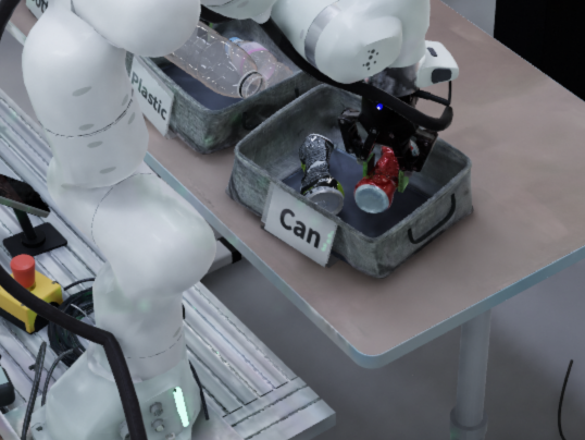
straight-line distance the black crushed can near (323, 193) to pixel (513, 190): 0.29 m
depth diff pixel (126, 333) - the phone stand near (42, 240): -0.45 m
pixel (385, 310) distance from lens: 2.21 m
